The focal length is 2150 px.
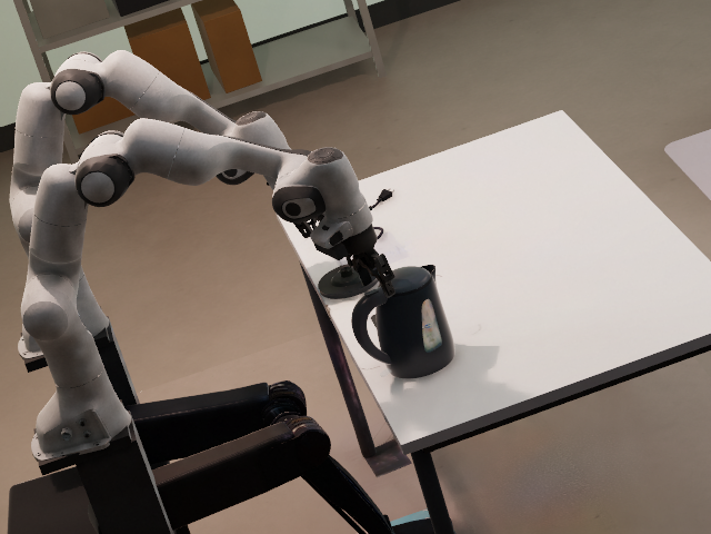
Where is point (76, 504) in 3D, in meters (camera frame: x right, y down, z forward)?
(-0.658, 0.559, 5.074)

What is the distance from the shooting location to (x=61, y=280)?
450.1cm

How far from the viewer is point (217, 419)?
16.688 feet

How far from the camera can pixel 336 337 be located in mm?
5622

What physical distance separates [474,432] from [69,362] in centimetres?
87.0

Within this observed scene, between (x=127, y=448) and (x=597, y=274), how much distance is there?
1093mm

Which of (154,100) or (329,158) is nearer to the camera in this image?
(329,158)

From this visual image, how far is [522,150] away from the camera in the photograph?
5403mm

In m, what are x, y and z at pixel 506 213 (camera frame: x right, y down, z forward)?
(0.358, -0.128, 5.118)

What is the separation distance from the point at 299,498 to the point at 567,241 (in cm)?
121.1

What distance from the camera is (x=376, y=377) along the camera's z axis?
15.058 feet

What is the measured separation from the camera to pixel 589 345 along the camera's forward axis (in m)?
4.471

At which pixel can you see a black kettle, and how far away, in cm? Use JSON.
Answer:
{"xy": [429, 337], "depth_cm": 450.6}

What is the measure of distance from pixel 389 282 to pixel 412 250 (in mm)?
646

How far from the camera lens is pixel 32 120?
4.852m

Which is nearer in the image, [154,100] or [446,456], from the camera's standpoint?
[154,100]

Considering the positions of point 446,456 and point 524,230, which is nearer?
point 524,230

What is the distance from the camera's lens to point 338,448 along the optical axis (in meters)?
5.865
